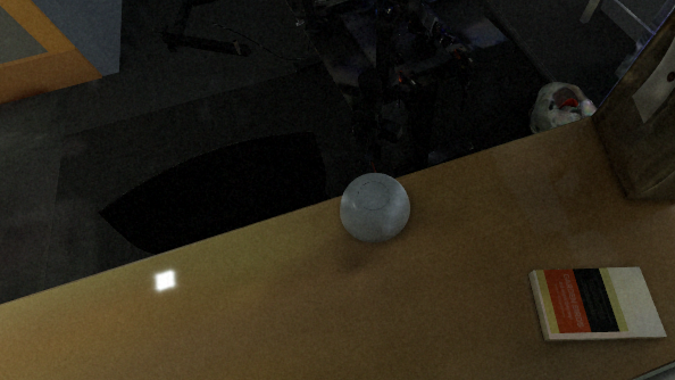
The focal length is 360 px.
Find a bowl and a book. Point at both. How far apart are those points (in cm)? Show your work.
Bowl: at (367, 198), depth: about 80.0 cm
Book: at (572, 299), depth: about 70.8 cm
Gap in the image plane: about 44.4 cm
Depth gap = 80.0 - 70.8 = 9.2 cm
Straight-line distance = sqrt(gap in the image plane^2 + depth gap^2) = sqrt(44.4^2 + 9.2^2) = 45.3 cm
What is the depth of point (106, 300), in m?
0.789
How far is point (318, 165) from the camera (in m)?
0.887
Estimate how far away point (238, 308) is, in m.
0.765
